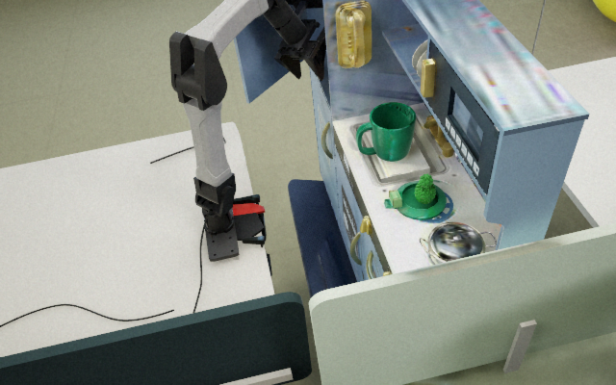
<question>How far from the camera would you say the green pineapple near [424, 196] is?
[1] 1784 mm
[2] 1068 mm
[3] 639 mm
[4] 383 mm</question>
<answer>[2]</answer>
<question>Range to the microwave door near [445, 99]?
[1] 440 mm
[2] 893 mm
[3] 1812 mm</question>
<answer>[2]</answer>
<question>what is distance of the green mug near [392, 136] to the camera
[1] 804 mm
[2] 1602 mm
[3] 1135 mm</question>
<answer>[3]</answer>
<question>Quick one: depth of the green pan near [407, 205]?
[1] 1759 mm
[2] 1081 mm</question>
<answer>[2]</answer>
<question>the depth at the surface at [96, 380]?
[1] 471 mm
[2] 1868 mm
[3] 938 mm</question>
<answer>[3]</answer>
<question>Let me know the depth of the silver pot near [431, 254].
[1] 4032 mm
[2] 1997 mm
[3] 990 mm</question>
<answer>[3]</answer>
